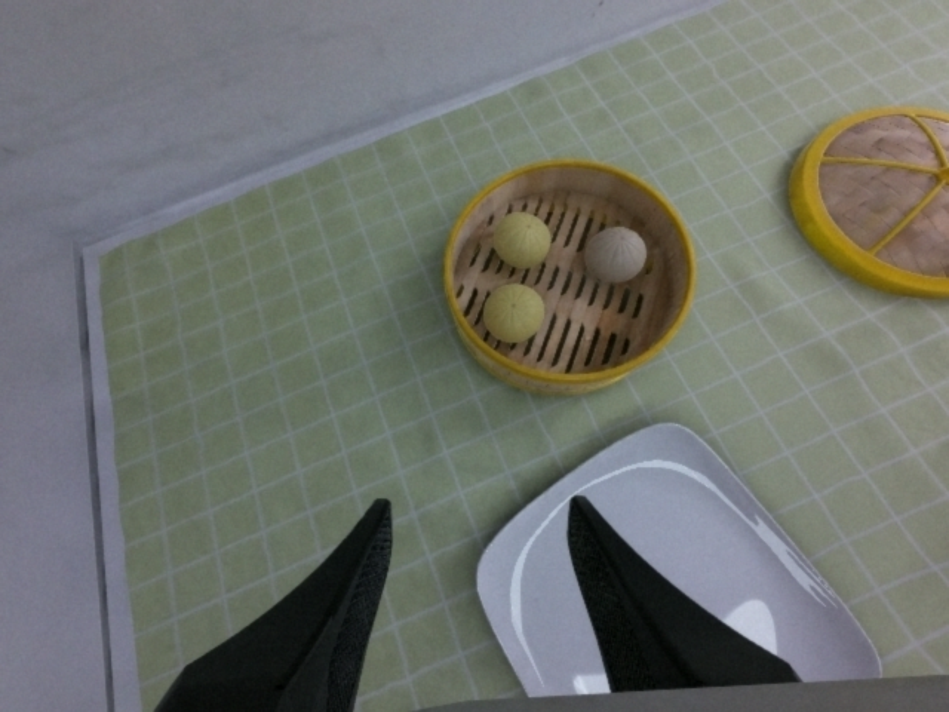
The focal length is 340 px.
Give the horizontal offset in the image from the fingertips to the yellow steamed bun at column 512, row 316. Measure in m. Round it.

0.03 metres right.

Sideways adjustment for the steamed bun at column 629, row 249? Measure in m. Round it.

Around 0.13 metres right.

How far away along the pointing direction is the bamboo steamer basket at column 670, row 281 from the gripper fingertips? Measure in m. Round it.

The bamboo steamer basket at column 670, row 281: 0.23 metres.

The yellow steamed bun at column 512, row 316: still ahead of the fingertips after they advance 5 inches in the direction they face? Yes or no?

Yes.

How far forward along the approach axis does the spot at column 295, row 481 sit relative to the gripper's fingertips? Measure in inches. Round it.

It's 7 inches.

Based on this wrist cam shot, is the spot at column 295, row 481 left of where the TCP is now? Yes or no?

Yes.

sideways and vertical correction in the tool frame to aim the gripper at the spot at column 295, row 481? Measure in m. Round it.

It's 0.18 metres left and 0.12 metres down.

